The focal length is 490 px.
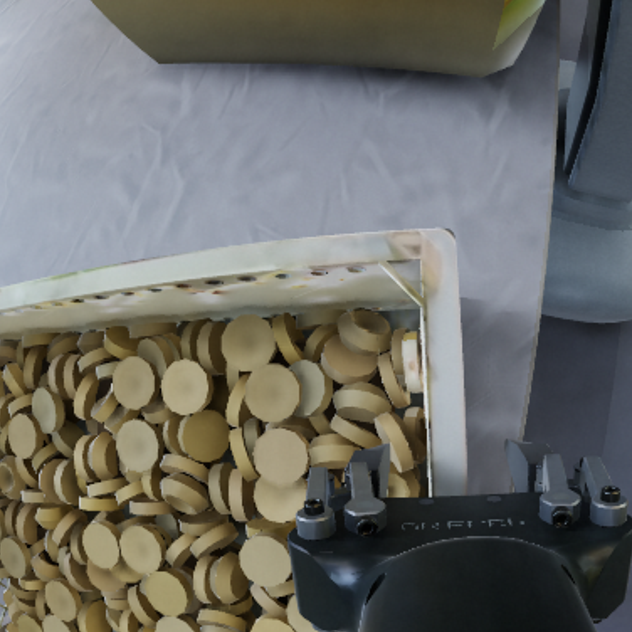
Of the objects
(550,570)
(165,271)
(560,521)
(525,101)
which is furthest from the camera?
(525,101)

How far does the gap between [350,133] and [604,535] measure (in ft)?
1.173

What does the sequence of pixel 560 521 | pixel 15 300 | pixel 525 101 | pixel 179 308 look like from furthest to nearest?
pixel 525 101 > pixel 179 308 > pixel 15 300 > pixel 560 521

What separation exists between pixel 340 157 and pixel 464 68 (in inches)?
4.94

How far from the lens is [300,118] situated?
1.313ft

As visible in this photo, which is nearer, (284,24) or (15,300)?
(15,300)

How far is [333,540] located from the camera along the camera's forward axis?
11.5 cm

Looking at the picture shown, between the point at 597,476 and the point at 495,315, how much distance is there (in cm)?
23.3

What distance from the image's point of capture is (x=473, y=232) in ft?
1.159

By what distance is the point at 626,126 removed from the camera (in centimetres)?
50.9

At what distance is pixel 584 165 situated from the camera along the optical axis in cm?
64.4

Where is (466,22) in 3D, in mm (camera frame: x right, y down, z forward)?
(89, -197, 277)

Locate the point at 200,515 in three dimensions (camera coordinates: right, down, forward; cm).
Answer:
(-9.3, 14.9, 35.3)

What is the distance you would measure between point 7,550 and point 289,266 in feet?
1.223

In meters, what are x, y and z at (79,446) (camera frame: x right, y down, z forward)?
(-0.187, 0.094, 0.348)

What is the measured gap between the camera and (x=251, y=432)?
32.3 centimetres

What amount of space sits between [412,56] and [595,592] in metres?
0.378

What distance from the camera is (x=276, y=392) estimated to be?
317 mm

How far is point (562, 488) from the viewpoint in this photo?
0.377 ft

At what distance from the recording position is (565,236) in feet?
2.623

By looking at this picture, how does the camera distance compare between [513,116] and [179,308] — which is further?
[513,116]

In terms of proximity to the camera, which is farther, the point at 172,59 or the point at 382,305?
the point at 172,59
